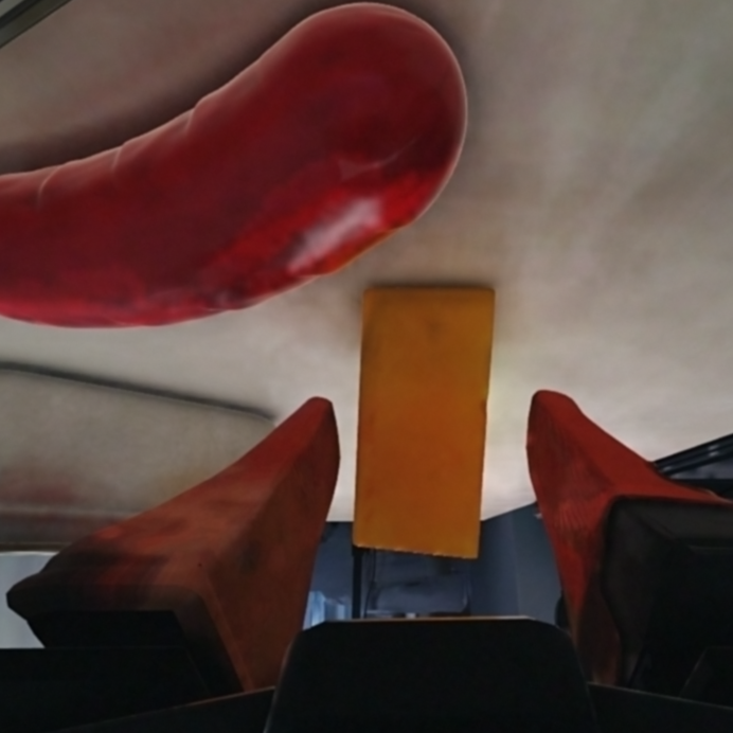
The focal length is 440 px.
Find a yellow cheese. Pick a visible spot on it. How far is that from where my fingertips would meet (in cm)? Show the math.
Where the fingertips would meet: at (432, 421), depth ≈ 12.4 cm
Yellow cheese: at (415, 336), depth ≈ 11.5 cm
Ahead = object depth − fingertip depth = 11.5 − 12.4 = -0.9 cm
Right of the fingertips ≈ -0.5 cm
Down from the fingertips ≈ -2.3 cm
Total distance = √(ahead² + right² + down²) = √((-0.9)² + (-0.5)² + (-2.3)²) = 2.5 cm
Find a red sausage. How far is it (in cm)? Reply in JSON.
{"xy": [183, 252], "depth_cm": 6.1}
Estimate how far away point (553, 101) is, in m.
0.07
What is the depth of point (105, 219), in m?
0.06
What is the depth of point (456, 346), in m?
0.12
